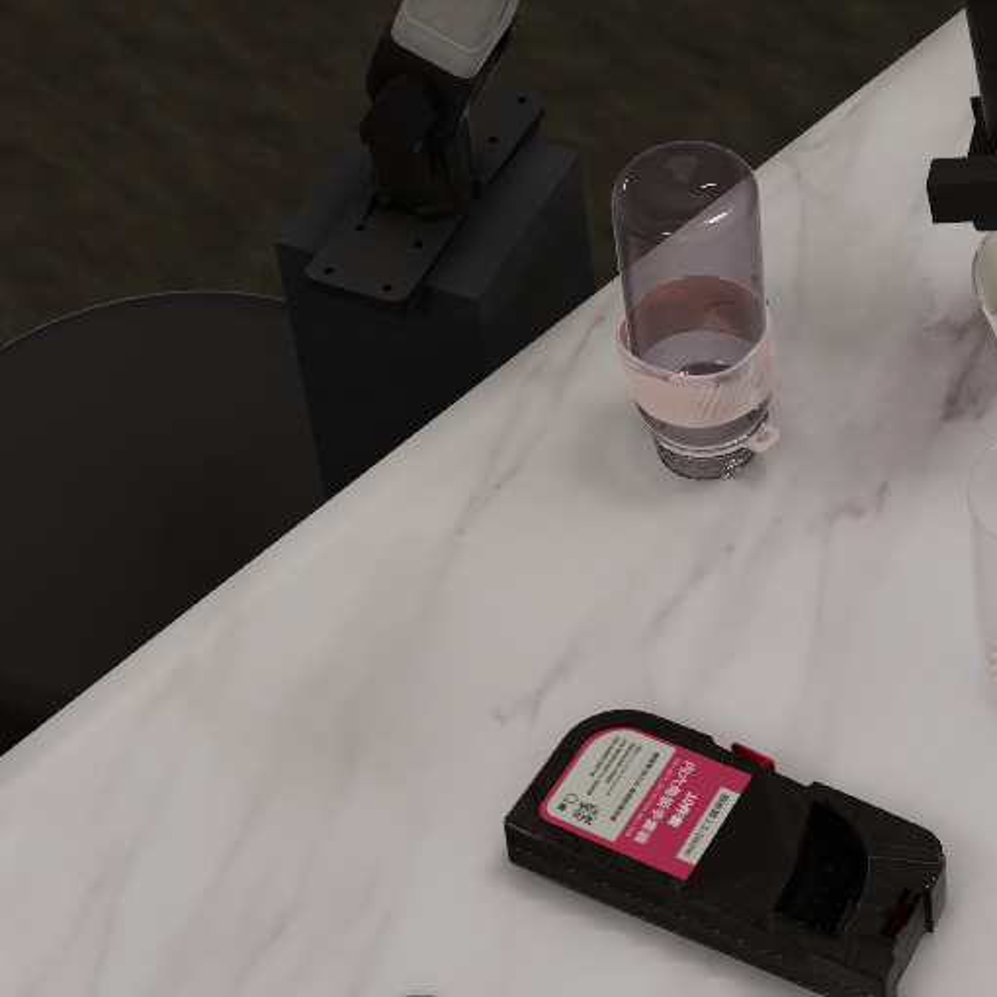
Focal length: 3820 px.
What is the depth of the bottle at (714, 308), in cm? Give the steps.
Physical span ~ 8.1 cm
Endpoints: (622, 318), (767, 303)
Span in the image = sqrt((767 - 622)**2 + (318 - 303)**2) = 146 px
Depth = focal length * physical span / span in the image = 3820 * 8.1 / 146 = 211.9 cm
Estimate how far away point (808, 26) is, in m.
3.525
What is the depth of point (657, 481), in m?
2.182
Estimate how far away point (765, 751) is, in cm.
204.3
